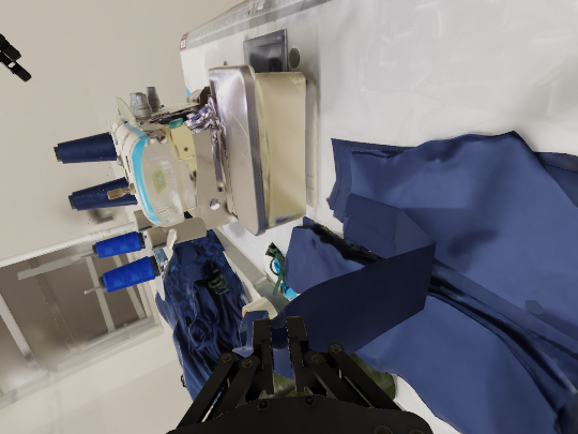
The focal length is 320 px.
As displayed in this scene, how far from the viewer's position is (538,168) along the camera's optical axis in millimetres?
241

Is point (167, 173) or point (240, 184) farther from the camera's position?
point (240, 184)

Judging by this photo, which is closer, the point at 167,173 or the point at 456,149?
the point at 456,149

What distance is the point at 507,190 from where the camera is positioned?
0.26m

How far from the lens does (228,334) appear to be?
0.78m

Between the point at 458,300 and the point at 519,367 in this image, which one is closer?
the point at 519,367

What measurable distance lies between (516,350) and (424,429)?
0.20m

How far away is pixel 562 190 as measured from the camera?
0.23m

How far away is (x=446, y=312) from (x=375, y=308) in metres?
0.11

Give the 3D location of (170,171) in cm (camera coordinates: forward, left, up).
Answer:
(39.8, 15.8, 5.9)

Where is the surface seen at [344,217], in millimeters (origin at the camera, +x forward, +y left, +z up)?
(431, -63, 1)

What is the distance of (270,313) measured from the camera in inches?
24.78

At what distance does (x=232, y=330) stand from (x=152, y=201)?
19.42 inches

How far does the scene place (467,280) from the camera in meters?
0.31

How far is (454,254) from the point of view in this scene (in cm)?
31.2

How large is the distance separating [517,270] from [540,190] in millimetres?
65

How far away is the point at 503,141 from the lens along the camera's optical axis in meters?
0.25
